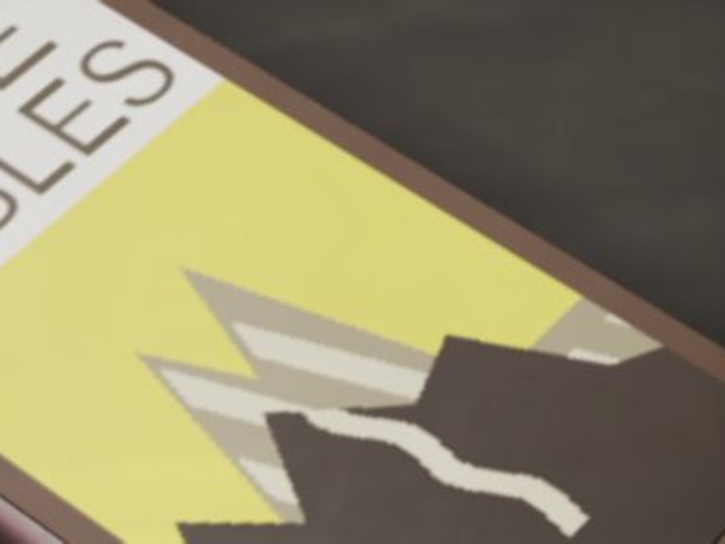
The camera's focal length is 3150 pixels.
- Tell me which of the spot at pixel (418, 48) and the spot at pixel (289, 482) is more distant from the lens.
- The spot at pixel (418, 48)
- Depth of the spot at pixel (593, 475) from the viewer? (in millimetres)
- 479 mm
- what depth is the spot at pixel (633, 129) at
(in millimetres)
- 553 mm
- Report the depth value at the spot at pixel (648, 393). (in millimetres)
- 489 mm
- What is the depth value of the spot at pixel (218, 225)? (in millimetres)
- 513 mm
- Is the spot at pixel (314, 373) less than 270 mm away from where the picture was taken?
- No
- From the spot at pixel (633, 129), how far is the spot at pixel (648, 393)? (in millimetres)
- 77 mm
